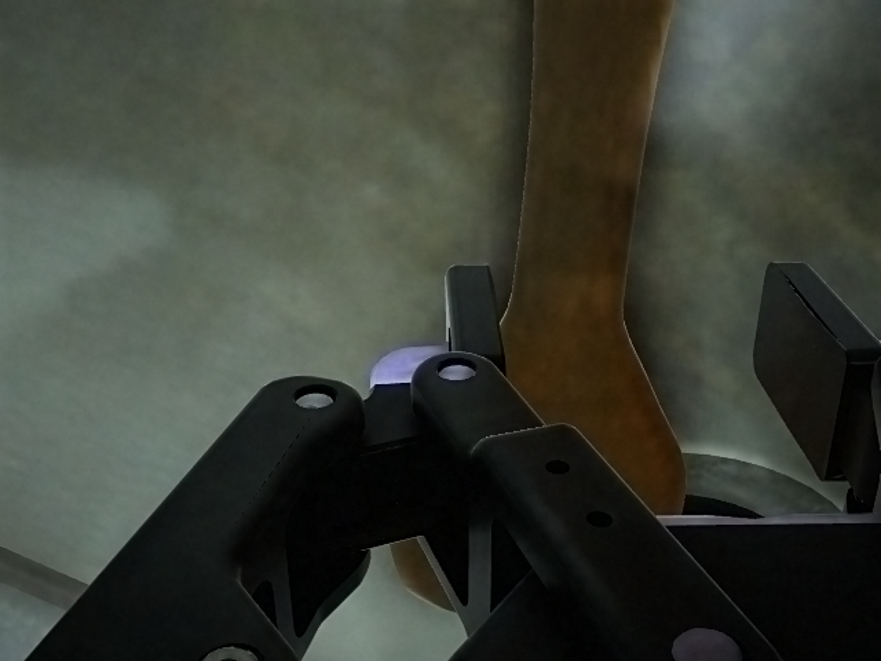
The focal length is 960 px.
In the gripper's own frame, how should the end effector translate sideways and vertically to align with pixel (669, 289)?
Right 2.0 cm, down 1.5 cm.
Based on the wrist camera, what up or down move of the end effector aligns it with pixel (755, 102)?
Up 3.0 cm.
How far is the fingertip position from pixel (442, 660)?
18.7 cm.
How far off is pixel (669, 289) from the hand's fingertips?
4.9 cm.
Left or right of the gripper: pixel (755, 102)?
Right.
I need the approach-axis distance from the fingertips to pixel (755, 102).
3.0 cm.
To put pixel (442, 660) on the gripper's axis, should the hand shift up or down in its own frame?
Down.
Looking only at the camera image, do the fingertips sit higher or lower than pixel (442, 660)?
Higher.
